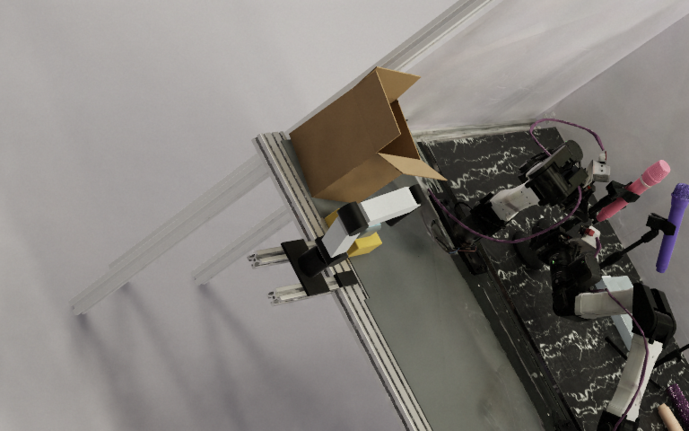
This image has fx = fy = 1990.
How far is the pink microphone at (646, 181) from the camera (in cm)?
477.6
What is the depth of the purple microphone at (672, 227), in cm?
522.6
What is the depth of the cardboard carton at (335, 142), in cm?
448.2
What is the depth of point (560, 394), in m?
4.786
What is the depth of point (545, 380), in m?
4.766
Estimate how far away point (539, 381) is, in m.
4.745
